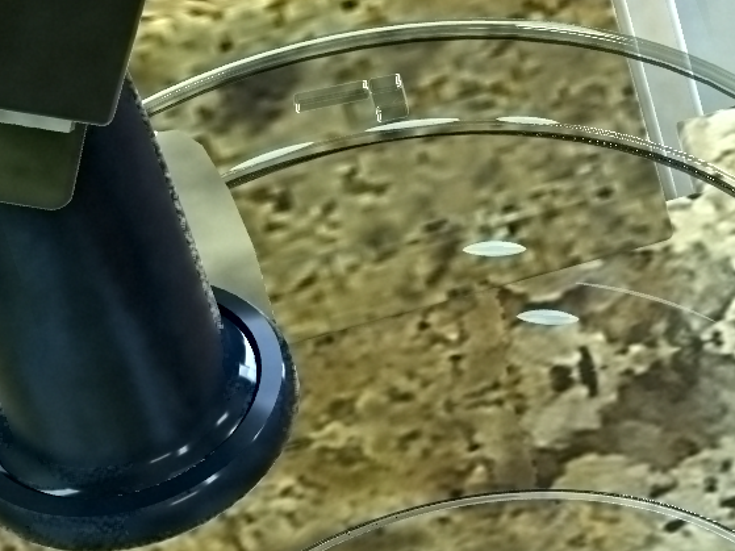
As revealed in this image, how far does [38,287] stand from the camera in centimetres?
119.3

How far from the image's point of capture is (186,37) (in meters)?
1.459

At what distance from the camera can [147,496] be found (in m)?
1.219

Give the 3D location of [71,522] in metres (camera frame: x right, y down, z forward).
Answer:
(-0.054, 0.045, 1.221)

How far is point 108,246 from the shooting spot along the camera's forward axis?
3.907 ft

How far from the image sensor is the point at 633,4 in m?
1.570

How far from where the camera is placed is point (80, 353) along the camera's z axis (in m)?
1.203

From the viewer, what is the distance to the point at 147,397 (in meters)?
1.214

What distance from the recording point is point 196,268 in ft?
3.991

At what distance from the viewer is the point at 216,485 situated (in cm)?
122.1
